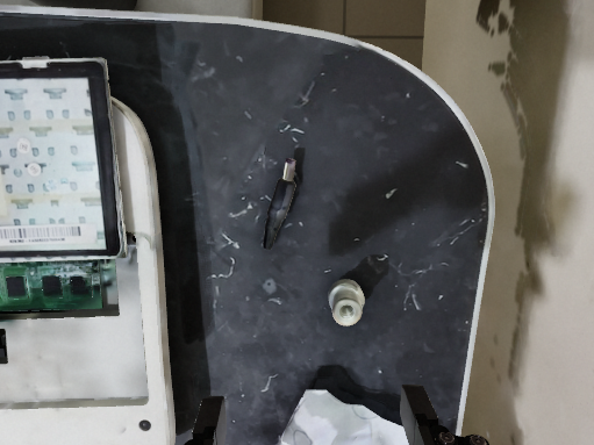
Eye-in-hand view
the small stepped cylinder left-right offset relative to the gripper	Right: 20 mm.
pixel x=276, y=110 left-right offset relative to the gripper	Left: 16 mm.
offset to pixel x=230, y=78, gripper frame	Left: 40 mm, up: 125 mm and forward: 94 mm.
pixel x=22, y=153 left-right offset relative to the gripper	Left: 135 mm.
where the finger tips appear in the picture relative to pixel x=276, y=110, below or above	Below.
